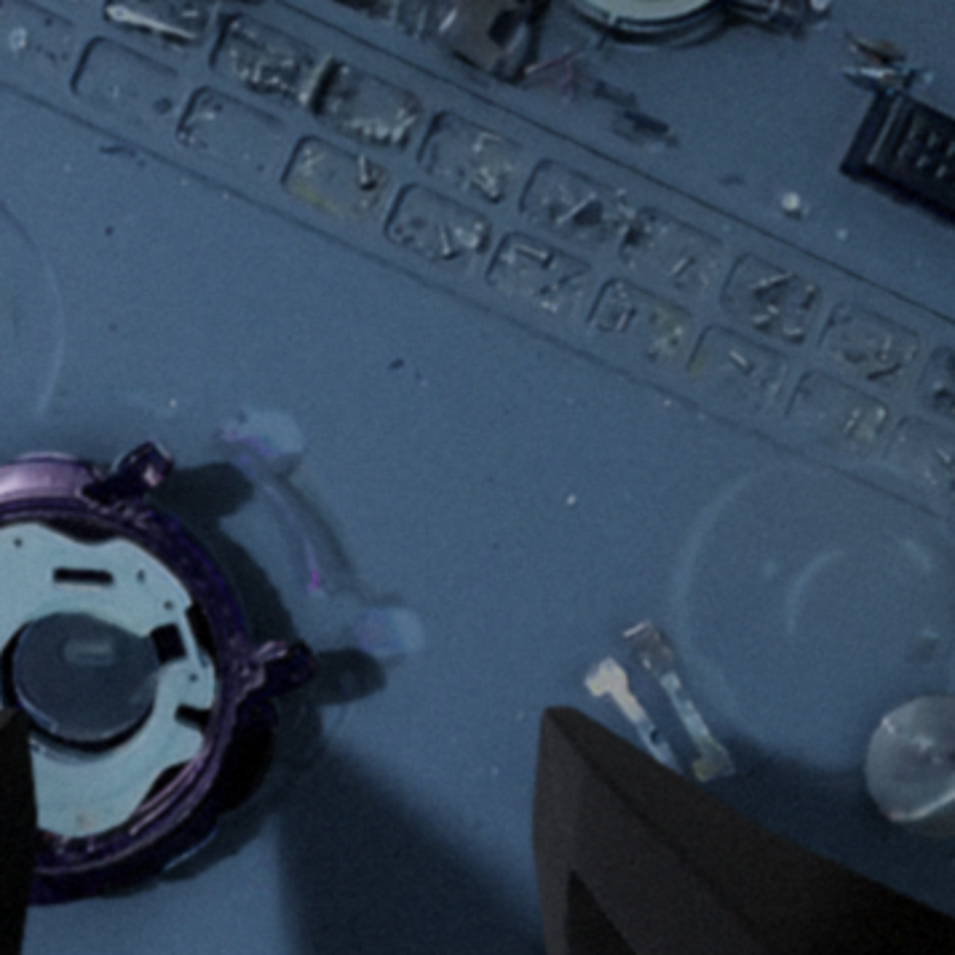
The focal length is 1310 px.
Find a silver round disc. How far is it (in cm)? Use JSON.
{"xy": [918, 747], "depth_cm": 17.7}
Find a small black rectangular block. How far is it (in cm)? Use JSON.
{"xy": [889, 156], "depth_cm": 17.0}
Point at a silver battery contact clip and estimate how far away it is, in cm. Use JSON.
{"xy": [605, 680], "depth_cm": 17.4}
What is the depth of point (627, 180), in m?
0.17
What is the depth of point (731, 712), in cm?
17.9
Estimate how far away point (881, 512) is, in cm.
17.8
